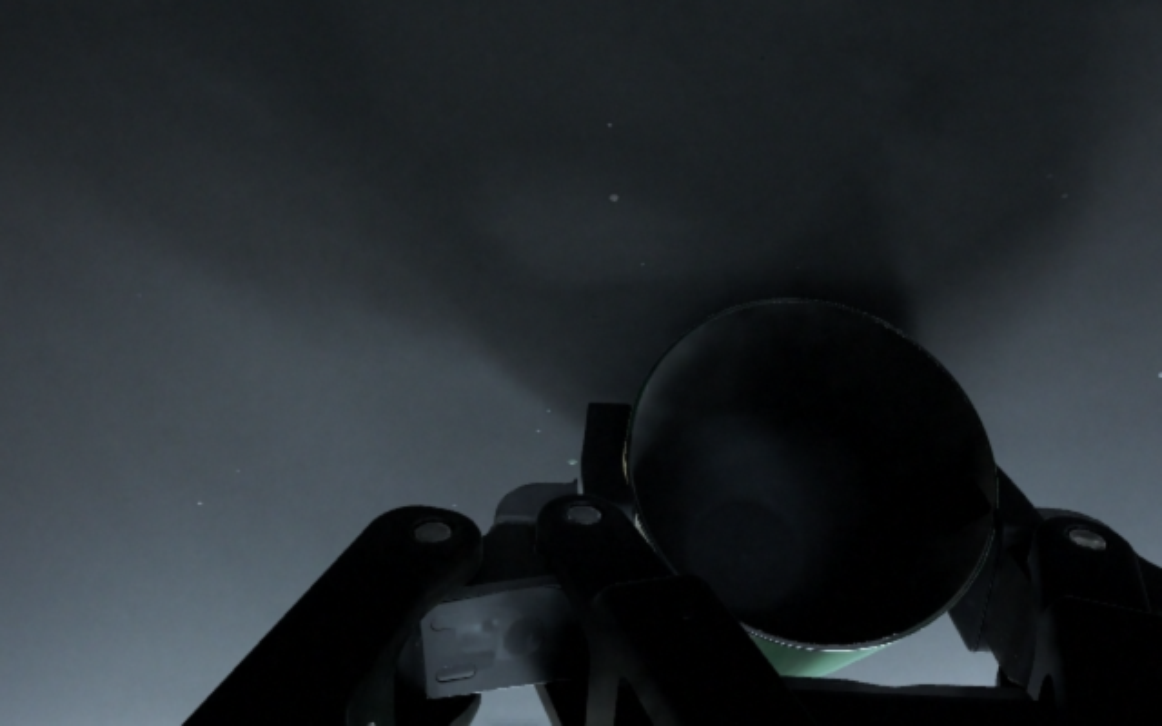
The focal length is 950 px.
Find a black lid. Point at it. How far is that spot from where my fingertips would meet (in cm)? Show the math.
Where the fingertips would meet: at (762, 451), depth ≈ 17.1 cm
Black lid: at (821, 452), depth ≈ 18.3 cm
Forward = object depth − fingertip depth = 18.3 − 17.1 = 1.2 cm
Right of the fingertips ≈ 1.4 cm
Down from the fingertips ≈ 0.1 cm
Total distance = √(forward² + right² + down²) = √(1.2² + 1.4² + 0.1²) = 1.8 cm
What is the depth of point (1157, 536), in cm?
23.4
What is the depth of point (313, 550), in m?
0.246
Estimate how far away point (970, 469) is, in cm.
14.3
